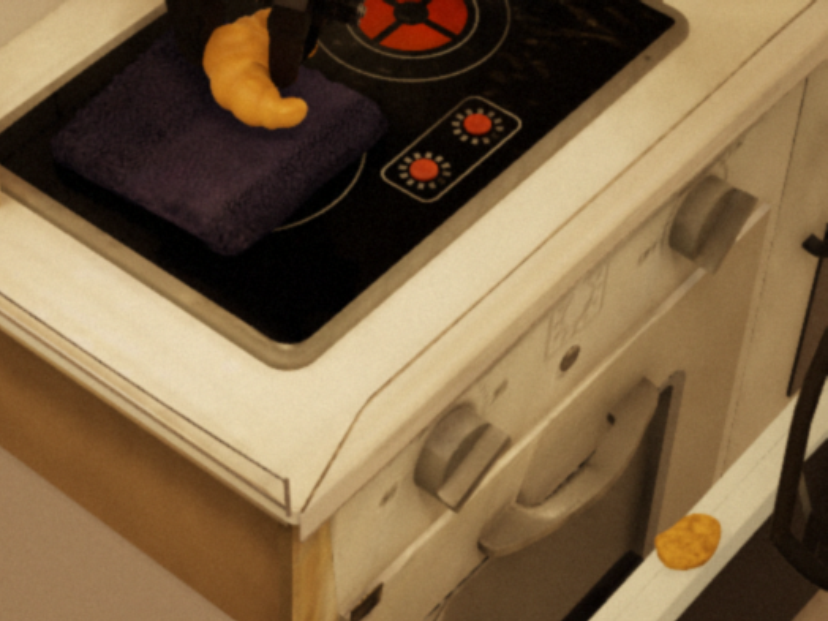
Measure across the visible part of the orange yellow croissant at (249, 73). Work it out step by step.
Actual size ≈ 4.8 cm
Edge pixels: (232, 24), (270, 129)
Size in pixels = √((270 - 232)² + (129 - 24)²) = 112 px
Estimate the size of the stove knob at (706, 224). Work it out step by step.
Actual size ≈ 3.8 cm
Edge pixels: (687, 258), (730, 183)
Size in pixels = √((730 - 687)² + (258 - 183)²) = 86 px
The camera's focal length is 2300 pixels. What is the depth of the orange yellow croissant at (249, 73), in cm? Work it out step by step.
Distance = focal length · actual size / size in pixels = 2300 · 4.8 / 112 = 98.6 cm
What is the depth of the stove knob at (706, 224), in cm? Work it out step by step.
Distance = focal length · actual size / size in pixels = 2300 · 3.8 / 86 = 101.6 cm
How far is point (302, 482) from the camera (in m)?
0.871
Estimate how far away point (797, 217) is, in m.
1.155
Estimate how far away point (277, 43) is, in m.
0.933
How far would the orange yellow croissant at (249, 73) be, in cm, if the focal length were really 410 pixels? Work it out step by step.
Distance = focal length · actual size / size in pixels = 410 · 4.8 / 112 = 17.6 cm
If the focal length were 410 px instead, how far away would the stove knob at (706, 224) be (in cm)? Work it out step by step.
Distance = focal length · actual size / size in pixels = 410 · 3.8 / 86 = 18.1 cm
